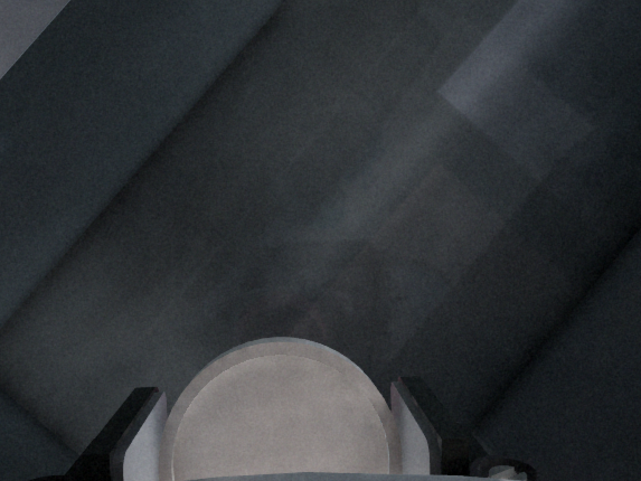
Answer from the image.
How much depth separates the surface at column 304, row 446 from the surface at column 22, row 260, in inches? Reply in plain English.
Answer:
The difference in camera distance, the surface at column 22, row 260 minus the surface at column 304, row 446, is 2.5 in.
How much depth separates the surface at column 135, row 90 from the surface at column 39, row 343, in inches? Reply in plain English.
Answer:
The difference in camera distance, the surface at column 39, row 343 minus the surface at column 135, row 90, is 2.1 in.
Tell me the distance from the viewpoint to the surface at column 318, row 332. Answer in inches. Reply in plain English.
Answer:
The distance from the camera to the surface at column 318, row 332 is 9.4 in.
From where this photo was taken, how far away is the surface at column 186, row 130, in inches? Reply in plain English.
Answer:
Along the camera's viewing axis, the surface at column 186, row 130 is 9.3 in out.
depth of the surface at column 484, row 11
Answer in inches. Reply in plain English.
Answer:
Along the camera's viewing axis, the surface at column 484, row 11 is 9.7 in out.
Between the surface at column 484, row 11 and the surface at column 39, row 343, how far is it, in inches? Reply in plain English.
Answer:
In the real scene, the surface at column 39, row 343 and the surface at column 484, row 11 are separated by 9.2 in, point to point.
